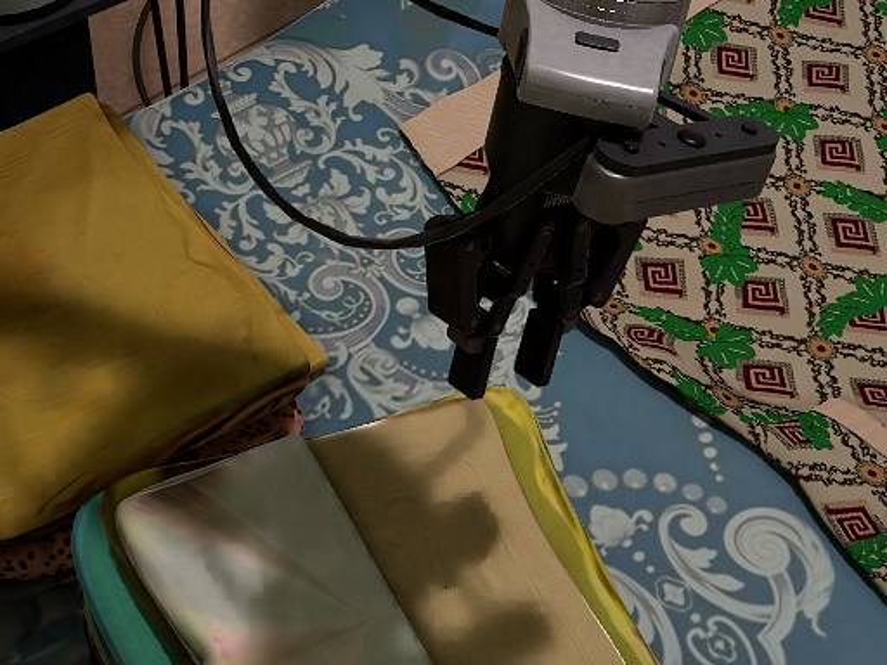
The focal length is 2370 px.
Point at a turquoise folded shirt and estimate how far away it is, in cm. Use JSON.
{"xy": [108, 589], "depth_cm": 132.6}
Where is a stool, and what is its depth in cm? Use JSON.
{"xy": [144, 14], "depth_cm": 232.5}
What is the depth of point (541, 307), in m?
1.254
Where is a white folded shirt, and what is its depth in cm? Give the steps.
Pixel: (258, 577)
Endpoints: (178, 638), (359, 535)
Span in pixels = sqrt((359 - 178)**2 + (638 - 535)**2) = 208 px
True span ~ 12.0 cm
Distance = focal length * true span / span in pixels = 2370 * 12.0 / 208 = 136.7 cm
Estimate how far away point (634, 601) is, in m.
1.490
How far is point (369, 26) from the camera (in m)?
1.747
